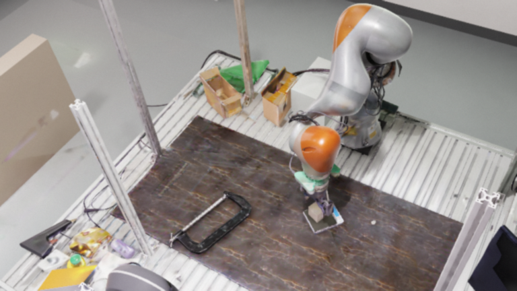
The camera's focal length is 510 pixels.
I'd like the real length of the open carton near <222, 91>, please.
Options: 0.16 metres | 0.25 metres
0.25 metres
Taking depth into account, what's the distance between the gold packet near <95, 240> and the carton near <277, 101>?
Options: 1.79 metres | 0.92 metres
0.92 metres
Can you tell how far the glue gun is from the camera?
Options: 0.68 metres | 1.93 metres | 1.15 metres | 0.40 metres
1.93 metres
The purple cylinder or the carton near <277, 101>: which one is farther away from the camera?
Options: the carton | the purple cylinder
the carton
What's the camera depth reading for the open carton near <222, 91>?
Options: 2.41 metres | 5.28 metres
2.41 metres
